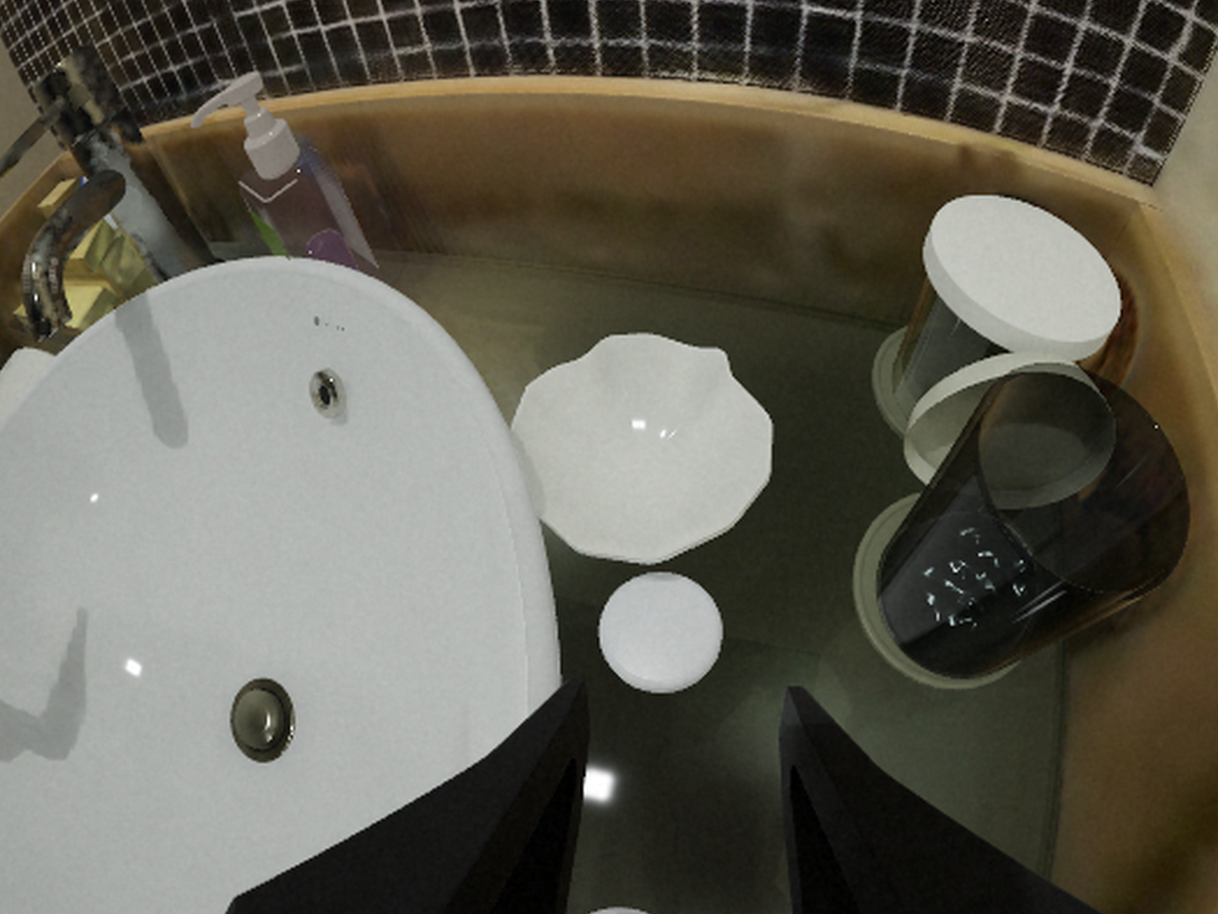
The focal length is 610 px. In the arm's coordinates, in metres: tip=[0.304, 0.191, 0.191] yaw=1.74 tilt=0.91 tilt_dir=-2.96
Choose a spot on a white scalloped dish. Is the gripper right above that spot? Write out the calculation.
White scalloped dish: at (698, 443)
Spot straight below the gripper: (691, 741)
Error right in the image: about 0.000 m
Error up in the image: about 0.115 m
Image right, in the arm's axes = (cos(yaw), sin(yaw)) = (cos(1.74), sin(1.74)) = (-0.168, 0.986)
Image up, in the arm's axes = (-sin(yaw), cos(yaw)) = (-0.986, -0.168)
Move = error right * image right + error up * image up = 0.000 * (-0.168, 0.986) + 0.115 * (-0.986, -0.168) = (-0.113, -0.019) m
New position = tip + move = (0.304, 0.191) + (-0.113, -0.019) = (0.191, 0.172) m
Distance to move = sqrt((-0.113)^2 + (-0.019)^2) = 0.115 m
Lined up (within 0.02 m)? 0.115 >= 0.02, so no
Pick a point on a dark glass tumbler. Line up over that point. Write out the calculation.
Dark glass tumbler: at (998, 529)
Spot straight below the gripper: (691, 741)
Error right in the image: about 0.072 m
Error up in the image: about 0.039 m
Image right, in the arm's axes = (cos(yaw), sin(yaw)) = (cos(1.74), sin(1.74)) = (-0.168, 0.986)
Image up, in the arm's axes = (-sin(yaw), cos(yaw)) = (-0.986, -0.168)
Move = error right * image right + error up * image up = 0.072 * (-0.168, 0.986) + 0.039 * (-0.986, -0.168) = (-0.051, 0.064) m
New position = tip + move = (0.304, 0.191) + (-0.051, 0.064) = (0.253, 0.255) m
Distance to move = sqrt((-0.051)^2 + 0.064^2) = 0.082 m
Lined up to begin with (within 0.02 m)? 0.082 >= 0.02, so no
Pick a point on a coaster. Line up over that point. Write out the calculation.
Coaster: at (863, 570)
Spot straight below the gripper: (691, 741)
Error right in the image: about 0.065 m
Error up in the image: about 0.064 m
Image right, in the arm's axes = (cos(yaw), sin(yaw)) = (cos(1.74), sin(1.74)) = (-0.168, 0.986)
Image up, in the arm's axes = (-sin(yaw), cos(yaw)) = (-0.986, -0.168)
Move = error right * image right + error up * image up = 0.065 * (-0.168, 0.986) + 0.064 * (-0.986, -0.168) = (-0.074, 0.053) m
New position = tip + move = (0.304, 0.191) + (-0.074, 0.053) = (0.230, 0.244) m
Distance to move = sqrt((-0.074)^2 + 0.053^2) = 0.091 m
Lined up to begin with (within 0.02 m)? 0.091 >= 0.02, so no
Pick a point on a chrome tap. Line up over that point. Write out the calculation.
Chrome tap: at (126, 187)
Spot straight below the gripper: (691, 741)
Error right in the image: about -0.348 m
Error up in the image: about 0.230 m
Image right, in the arm's axes = (cos(yaw), sin(yaw)) = (cos(1.74), sin(1.74)) = (-0.168, 0.986)
Image up, in the arm's axes = (-sin(yaw), cos(yaw)) = (-0.986, -0.168)
Move = error right * image right + error up * image up = -0.348 * (-0.168, 0.986) + 0.230 * (-0.986, -0.168) = (-0.168, -0.382) m
New position = tip + move = (0.304, 0.191) + (-0.168, -0.382) = (0.136, -0.191) m
Distance to move = sqrt((-0.168)^2 + (-0.382)^2) = 0.417 m
Lined up to begin with (within 0.02 m)? 0.417 >= 0.02, so no
